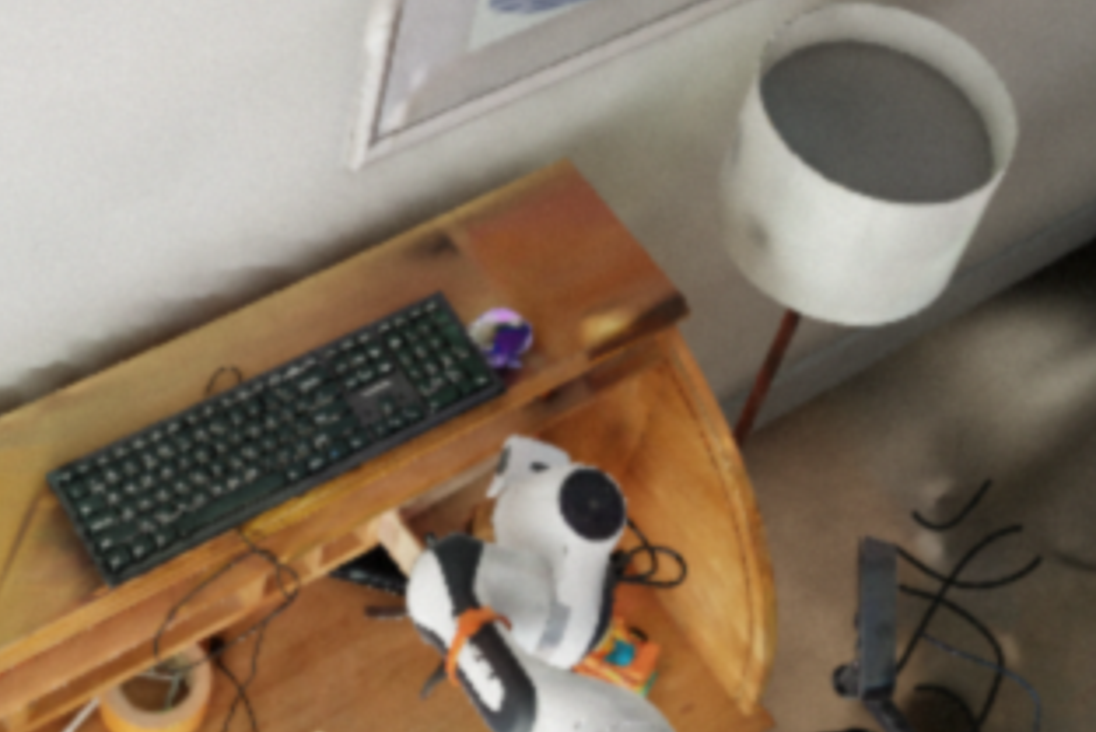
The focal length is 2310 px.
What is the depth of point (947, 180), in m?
2.605
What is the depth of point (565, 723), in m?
1.880
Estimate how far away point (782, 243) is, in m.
2.595
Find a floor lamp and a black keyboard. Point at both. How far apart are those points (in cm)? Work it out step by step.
Floor lamp: at (919, 113), depth ≈ 266.3 cm
Black keyboard: at (159, 464), depth ≈ 221.3 cm
Gap across the image ≈ 85.1 cm
Depth gap = 266.3 - 221.3 = 45.0 cm
Straight-line distance = √(gap across the image² + depth gap²) = √(85.1² + 45.0²) = 96.3 cm
